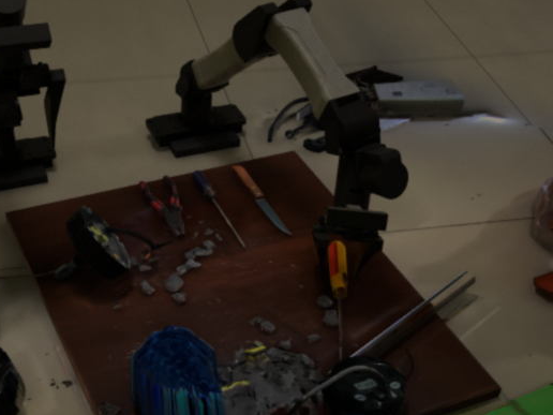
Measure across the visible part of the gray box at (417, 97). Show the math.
Physical size ~ 19.4 cm
Edge pixels: (377, 99), (464, 96)
Size in the image = sqrt((464 - 377)**2 + (99 - 96)**2) = 87 px
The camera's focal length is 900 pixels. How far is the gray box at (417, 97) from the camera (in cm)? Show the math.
Depth = focal length * physical size / size in the image = 900 * 19.4 / 87 = 200.7 cm
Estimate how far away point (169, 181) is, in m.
1.684
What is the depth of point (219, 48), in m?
1.620
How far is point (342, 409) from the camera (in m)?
1.250
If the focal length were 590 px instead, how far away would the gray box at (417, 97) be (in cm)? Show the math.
Depth = focal length * physical size / size in the image = 590 * 19.4 / 87 = 131.6 cm
